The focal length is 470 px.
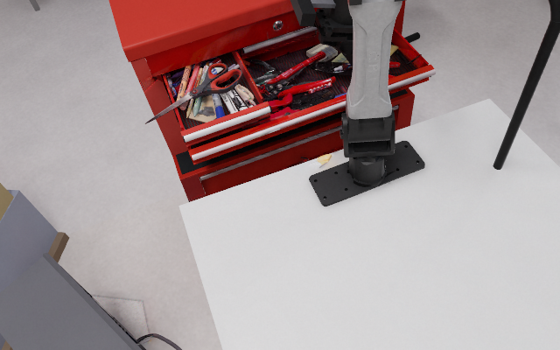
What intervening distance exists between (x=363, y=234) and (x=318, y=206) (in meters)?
0.094

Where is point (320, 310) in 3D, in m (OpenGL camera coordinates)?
(0.060, -0.200, -0.695)

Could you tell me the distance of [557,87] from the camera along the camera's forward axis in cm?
214.0

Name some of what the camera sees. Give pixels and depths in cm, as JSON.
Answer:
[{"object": "red handled wire stripper", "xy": [268, 96], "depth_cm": 96.1}, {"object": "large open red drawer", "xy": [195, 152], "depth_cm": 86.4}, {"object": "orange crayon marker", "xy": [186, 78], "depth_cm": 93.9}]

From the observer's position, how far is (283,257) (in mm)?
755

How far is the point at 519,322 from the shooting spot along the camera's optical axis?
25.73 inches

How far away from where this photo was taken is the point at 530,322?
65.2 cm

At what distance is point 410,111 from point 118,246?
49.78 inches

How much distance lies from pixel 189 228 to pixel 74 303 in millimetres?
577

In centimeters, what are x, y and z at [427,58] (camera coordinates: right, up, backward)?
(73.9, 58.5, -235.6)

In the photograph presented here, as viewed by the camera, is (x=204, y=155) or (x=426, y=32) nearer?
(x=204, y=155)

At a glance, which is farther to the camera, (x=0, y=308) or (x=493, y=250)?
(x=0, y=308)

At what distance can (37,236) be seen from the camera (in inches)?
69.64

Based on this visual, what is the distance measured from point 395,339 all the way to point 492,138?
42.3 centimetres

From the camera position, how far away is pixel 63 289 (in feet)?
3.997

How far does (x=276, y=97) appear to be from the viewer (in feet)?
3.141

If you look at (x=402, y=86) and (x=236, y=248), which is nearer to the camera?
(x=236, y=248)

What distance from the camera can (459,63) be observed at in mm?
2307
